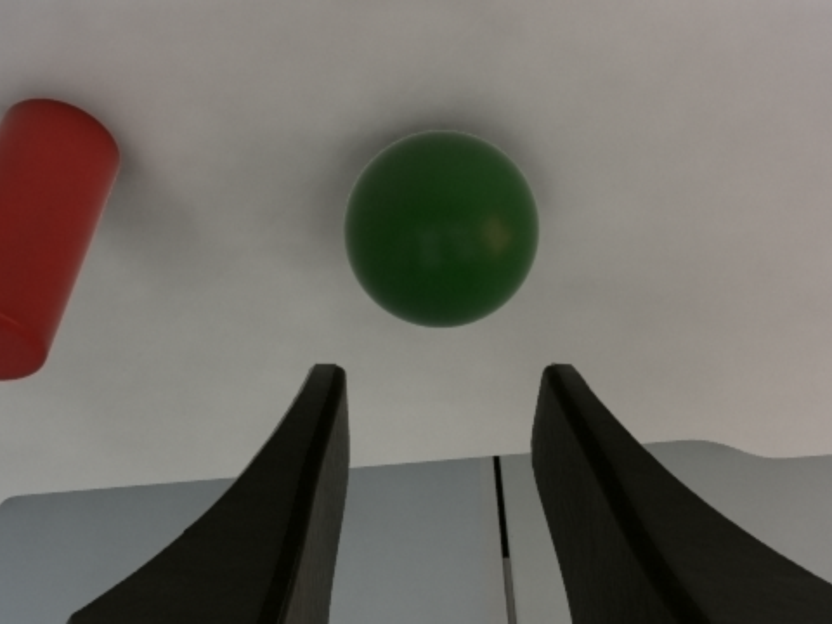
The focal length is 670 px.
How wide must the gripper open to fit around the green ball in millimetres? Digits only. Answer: 42
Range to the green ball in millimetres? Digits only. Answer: 133
